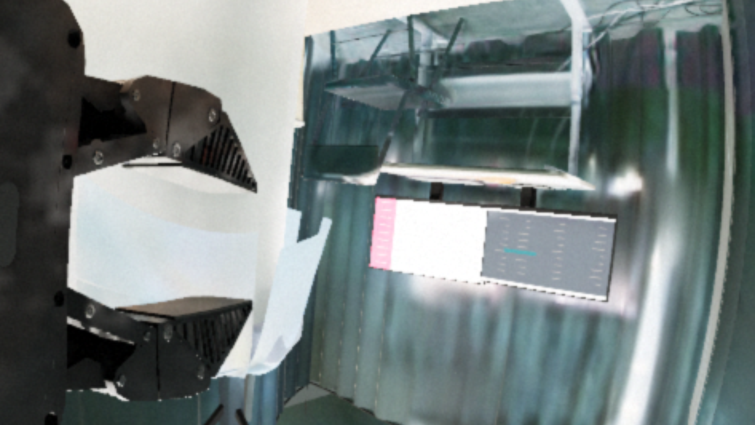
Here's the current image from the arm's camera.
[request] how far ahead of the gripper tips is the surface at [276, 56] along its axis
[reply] 1.1 in
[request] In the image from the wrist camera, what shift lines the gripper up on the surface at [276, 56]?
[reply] 0.4 in to the right and 4.0 in up
